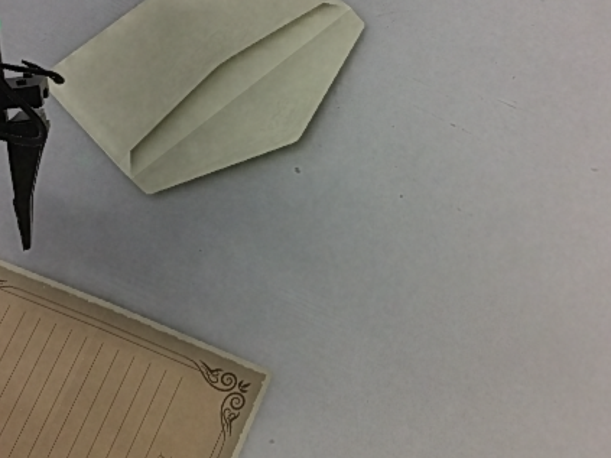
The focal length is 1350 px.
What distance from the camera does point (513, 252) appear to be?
0.984m

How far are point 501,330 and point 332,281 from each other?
4.91 inches

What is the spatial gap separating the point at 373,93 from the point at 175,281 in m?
0.210

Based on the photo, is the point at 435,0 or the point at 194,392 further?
the point at 435,0

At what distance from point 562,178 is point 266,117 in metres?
0.226

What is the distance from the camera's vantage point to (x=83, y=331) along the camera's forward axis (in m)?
0.940

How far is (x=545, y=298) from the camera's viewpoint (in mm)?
973

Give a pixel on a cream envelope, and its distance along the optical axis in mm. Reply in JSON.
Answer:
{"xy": [218, 52], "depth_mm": 1023}

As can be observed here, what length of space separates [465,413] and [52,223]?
32.2 centimetres

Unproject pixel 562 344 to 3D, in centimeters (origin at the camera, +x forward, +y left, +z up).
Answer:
(96.2, -18.2, -8.2)

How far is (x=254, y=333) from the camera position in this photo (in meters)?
0.953

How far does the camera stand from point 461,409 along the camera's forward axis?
94.2 cm

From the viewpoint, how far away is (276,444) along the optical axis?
0.927 meters

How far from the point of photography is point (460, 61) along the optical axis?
1.038 m

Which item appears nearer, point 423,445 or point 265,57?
point 423,445

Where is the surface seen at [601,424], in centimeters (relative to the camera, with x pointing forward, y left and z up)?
(94.3, -20.5, -13.5)

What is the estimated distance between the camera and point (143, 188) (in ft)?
3.228

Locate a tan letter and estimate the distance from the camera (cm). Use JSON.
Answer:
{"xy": [6, 357], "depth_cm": 93.3}
